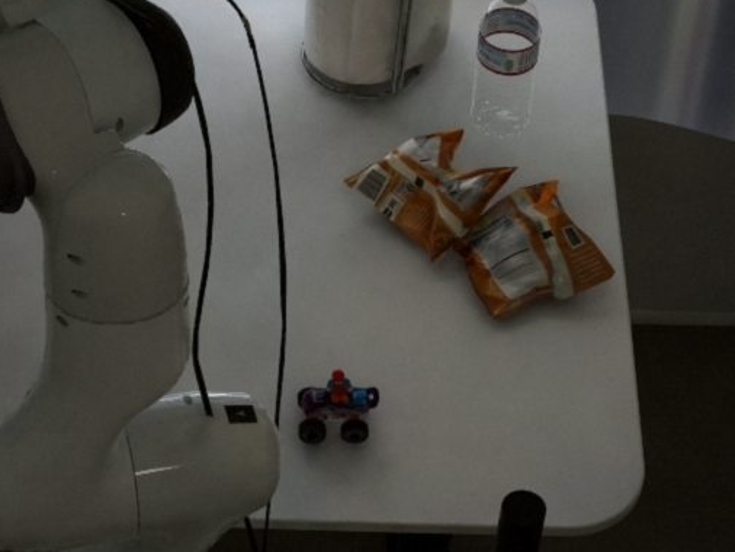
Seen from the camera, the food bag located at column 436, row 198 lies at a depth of two hundred eighty-six centimetres.
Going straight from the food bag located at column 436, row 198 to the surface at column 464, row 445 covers twenty-nine centimetres.
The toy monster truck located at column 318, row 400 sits two hundred sixty-eight centimetres from the camera.
